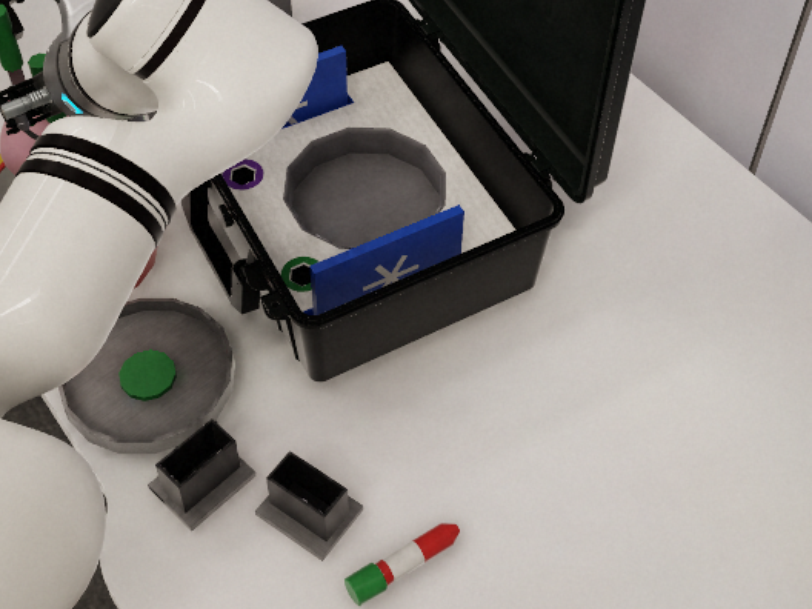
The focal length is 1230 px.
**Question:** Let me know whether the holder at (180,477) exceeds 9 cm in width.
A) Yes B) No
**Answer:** B)

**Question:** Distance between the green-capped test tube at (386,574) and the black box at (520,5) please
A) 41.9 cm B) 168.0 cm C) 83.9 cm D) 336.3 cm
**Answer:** A)

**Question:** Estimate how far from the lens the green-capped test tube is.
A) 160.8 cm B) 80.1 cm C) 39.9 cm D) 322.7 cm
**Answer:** B)

